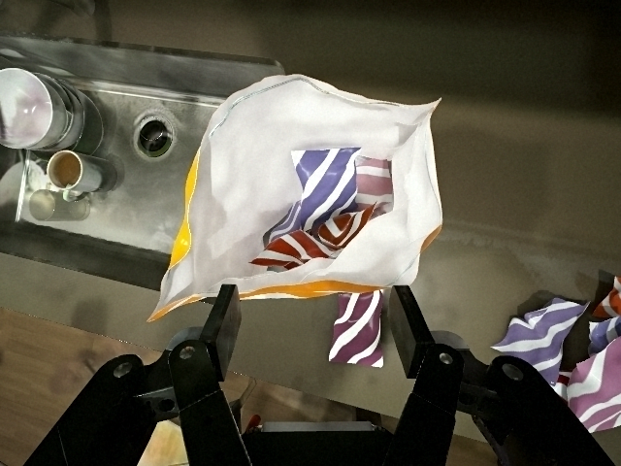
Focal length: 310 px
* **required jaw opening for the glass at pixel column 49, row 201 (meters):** 0.065
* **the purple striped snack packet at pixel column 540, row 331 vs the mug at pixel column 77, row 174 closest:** purple striped snack packet
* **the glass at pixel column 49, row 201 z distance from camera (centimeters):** 71.5
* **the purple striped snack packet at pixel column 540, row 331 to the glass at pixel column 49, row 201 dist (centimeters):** 97.1
